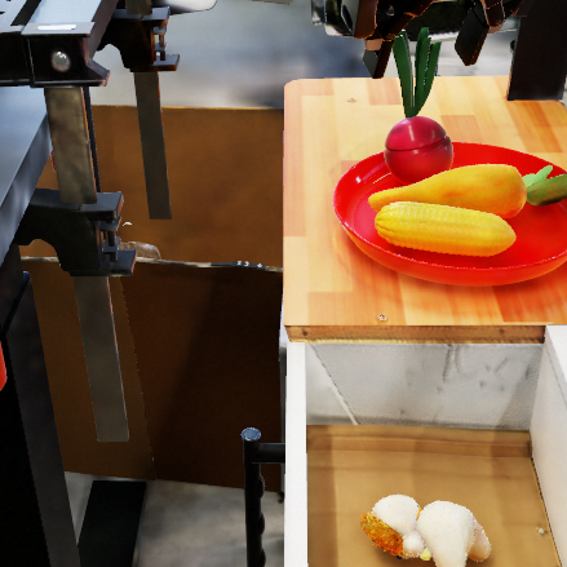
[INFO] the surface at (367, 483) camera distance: 63.3 cm
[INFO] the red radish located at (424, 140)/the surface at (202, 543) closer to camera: the red radish located at (424, 140)
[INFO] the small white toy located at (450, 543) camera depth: 55.3 cm
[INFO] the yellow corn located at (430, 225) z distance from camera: 66.1 cm
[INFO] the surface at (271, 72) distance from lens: 251.1 cm
